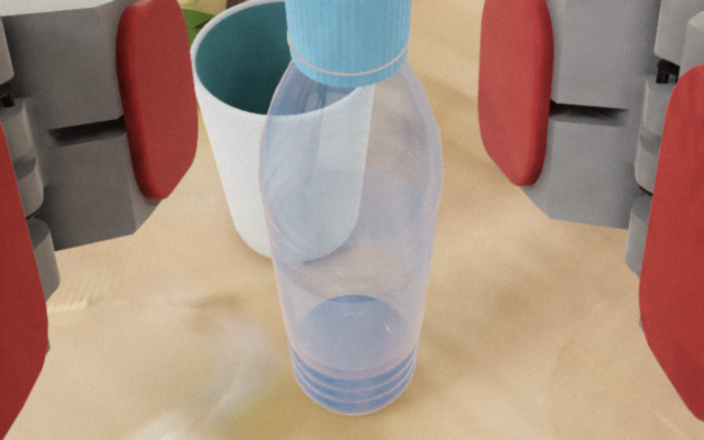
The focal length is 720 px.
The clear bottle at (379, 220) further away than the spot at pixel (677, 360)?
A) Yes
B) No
A)
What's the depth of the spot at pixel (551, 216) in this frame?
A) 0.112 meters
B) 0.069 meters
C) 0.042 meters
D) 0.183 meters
A)
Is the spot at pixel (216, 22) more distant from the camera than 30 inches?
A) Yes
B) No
B)
